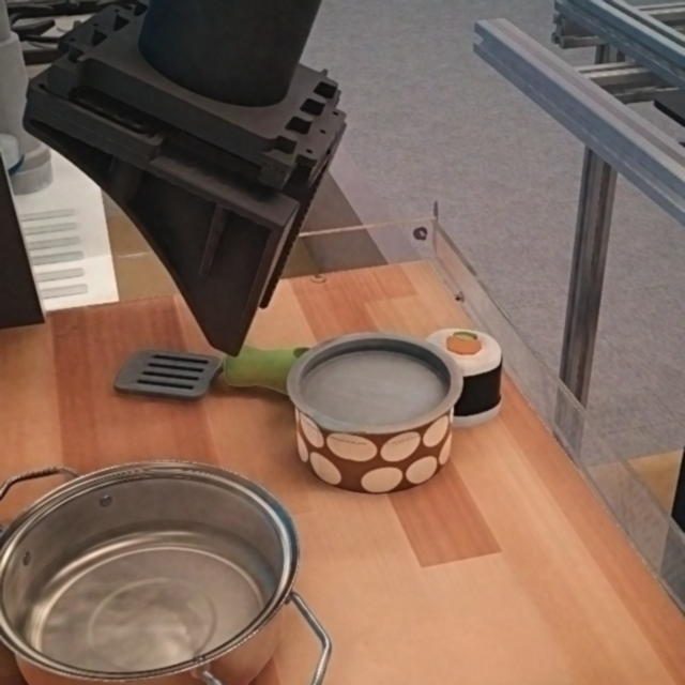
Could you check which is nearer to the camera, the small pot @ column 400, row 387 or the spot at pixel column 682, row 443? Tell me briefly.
the small pot @ column 400, row 387
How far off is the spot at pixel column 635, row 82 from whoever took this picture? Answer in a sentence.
Its depth is about 26.2 in.
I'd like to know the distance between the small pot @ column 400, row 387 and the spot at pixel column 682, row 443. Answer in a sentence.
My estimate is 37.5 in.
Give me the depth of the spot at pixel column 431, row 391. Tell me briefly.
17.0 in, roughly.
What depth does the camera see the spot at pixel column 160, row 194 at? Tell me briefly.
About 16.1 in from the camera.
